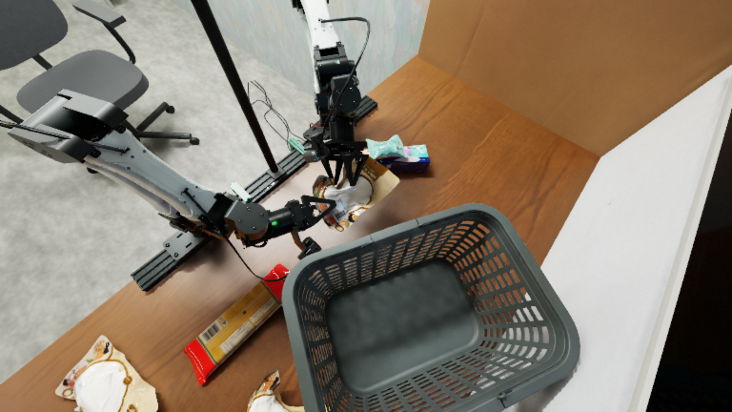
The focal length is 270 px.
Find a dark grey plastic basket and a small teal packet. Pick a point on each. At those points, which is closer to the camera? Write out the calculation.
Dark grey plastic basket: at (403, 334), depth ≈ 64.3 cm
Small teal packet: at (383, 151), depth ≈ 78.9 cm
Comparison: 64.3 < 78.9
Answer: dark grey plastic basket
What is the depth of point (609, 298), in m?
0.447
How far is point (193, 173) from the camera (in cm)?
168.5
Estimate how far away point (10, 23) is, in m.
1.187
